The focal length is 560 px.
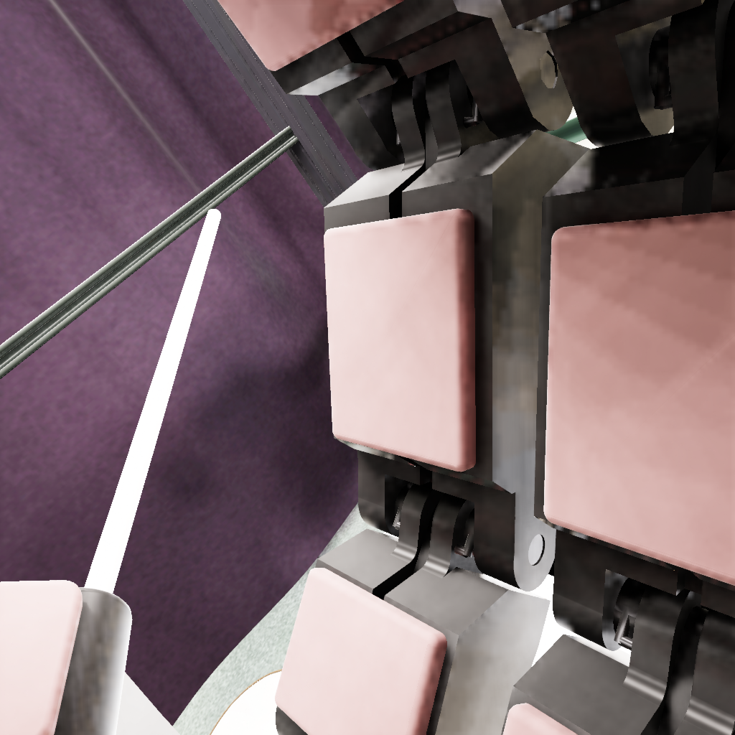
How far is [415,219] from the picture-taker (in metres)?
0.063

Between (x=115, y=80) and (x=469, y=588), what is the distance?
167.2 centimetres

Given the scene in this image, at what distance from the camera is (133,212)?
136.9 cm

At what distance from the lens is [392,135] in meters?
0.078

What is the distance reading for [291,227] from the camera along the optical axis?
1.772 m

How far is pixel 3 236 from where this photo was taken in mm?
1204

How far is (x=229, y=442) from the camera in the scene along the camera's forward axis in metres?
1.499

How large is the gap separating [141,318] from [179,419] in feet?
0.884

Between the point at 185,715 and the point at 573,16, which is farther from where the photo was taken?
the point at 185,715

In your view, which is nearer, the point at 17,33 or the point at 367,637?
the point at 367,637

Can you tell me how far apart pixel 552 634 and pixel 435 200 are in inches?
15.93

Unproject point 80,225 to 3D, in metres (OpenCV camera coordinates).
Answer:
(-0.660, -0.326, 1.279)

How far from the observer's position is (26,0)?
125.2 centimetres

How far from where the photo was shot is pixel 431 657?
0.062 m

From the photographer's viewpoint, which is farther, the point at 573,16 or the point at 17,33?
the point at 17,33

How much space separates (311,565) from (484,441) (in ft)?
5.565

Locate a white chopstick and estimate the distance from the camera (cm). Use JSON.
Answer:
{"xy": [133, 484], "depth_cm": 14.7}

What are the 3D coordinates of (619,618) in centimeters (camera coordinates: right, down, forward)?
(2.7, 2.7, 6.0)
